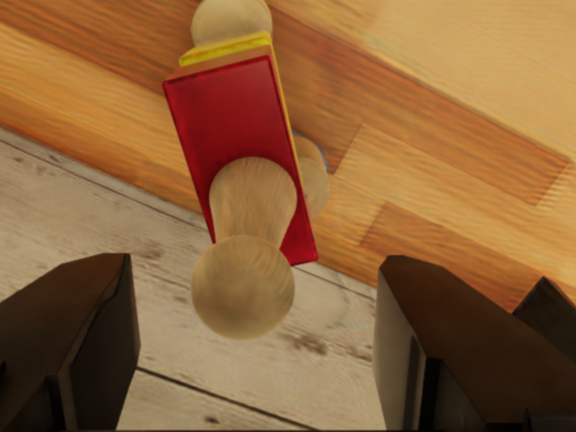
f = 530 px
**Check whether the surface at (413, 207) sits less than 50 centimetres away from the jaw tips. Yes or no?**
Yes

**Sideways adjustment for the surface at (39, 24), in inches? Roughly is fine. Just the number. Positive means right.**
-4

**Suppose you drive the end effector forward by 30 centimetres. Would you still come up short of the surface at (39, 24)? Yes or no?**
No

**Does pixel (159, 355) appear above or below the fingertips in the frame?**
Below

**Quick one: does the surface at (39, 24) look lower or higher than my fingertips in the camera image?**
Higher

